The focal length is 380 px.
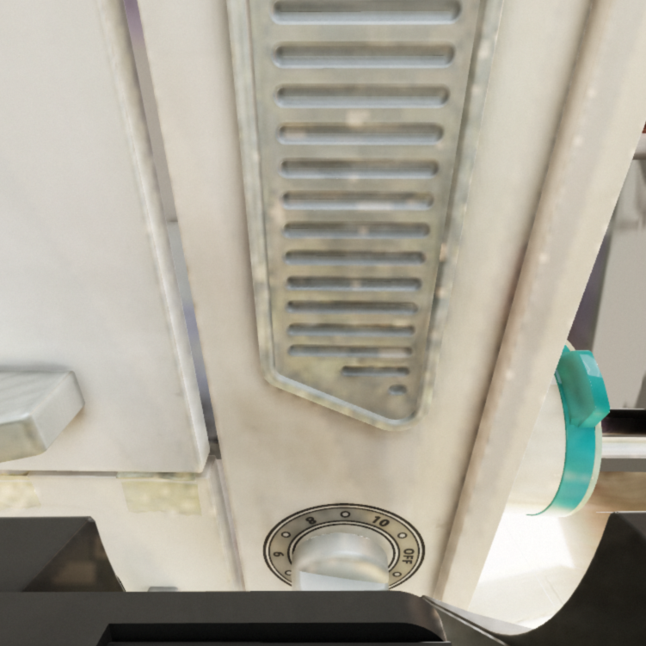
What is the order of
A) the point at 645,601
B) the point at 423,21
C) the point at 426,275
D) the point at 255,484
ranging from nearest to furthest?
1. the point at 645,601
2. the point at 423,21
3. the point at 426,275
4. the point at 255,484

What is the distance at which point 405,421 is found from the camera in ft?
0.338

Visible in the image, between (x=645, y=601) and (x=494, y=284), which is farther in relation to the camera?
(x=494, y=284)

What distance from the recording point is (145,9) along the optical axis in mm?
65

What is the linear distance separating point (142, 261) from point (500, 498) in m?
0.119

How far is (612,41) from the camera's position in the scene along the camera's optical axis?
0.062 metres

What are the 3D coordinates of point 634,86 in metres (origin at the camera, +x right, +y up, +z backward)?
(0.052, 0.040, -0.065)

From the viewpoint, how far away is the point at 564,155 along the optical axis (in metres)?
0.071

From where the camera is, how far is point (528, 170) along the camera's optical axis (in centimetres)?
7.6

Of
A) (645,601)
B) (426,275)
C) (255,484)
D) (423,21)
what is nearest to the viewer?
(645,601)

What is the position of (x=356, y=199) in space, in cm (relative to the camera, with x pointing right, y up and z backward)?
(0.7, 2.5, -7.7)

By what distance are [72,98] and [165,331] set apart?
0.049 metres

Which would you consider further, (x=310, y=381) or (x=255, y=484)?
(x=255, y=484)

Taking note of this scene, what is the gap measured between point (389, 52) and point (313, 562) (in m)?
0.142

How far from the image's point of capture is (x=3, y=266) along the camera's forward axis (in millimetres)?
85

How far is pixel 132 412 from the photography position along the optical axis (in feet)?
0.341

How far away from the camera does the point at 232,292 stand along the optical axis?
0.090 metres

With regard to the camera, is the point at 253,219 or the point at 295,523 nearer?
the point at 253,219

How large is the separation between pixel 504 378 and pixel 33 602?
9.4cm

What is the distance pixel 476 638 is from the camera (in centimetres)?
8.3

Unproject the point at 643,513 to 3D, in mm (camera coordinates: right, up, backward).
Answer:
(38, -23, -45)

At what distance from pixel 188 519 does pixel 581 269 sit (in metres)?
0.135
